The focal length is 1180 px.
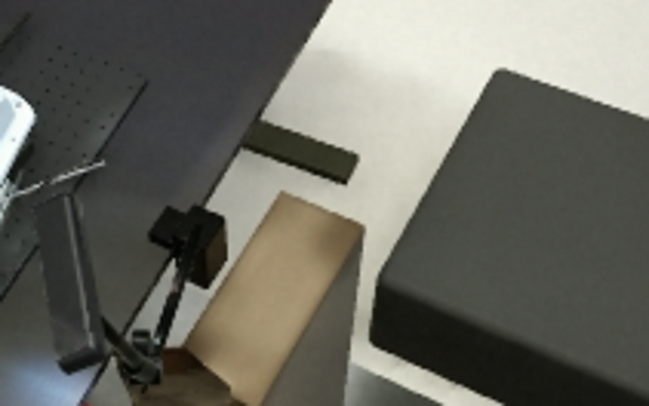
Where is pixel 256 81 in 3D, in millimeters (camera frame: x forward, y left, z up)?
(1610, 93, 165)

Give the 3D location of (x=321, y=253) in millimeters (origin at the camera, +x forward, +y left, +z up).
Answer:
(1518, 5, -65)

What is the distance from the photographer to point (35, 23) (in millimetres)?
1664

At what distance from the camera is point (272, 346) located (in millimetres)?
1436

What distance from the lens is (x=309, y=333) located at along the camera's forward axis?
1.485 m

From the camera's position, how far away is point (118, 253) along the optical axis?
1440 millimetres

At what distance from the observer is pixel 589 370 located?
1915 mm

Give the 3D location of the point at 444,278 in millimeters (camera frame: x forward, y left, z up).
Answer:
(1995, -195, -126)

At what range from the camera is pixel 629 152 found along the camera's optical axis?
216.3 centimetres

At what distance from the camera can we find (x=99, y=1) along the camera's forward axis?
169.1 cm

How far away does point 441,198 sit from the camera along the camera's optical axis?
2.090 meters

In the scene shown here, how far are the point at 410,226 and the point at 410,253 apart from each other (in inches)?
2.29

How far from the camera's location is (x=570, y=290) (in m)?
1.991
